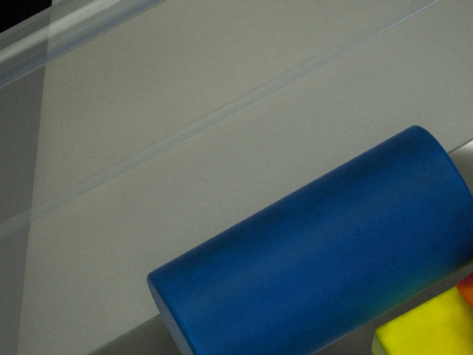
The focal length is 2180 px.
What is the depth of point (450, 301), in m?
0.425
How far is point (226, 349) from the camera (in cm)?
41.0
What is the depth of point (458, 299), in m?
0.426
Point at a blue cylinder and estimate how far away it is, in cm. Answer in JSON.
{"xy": [289, 303], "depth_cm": 41.2}
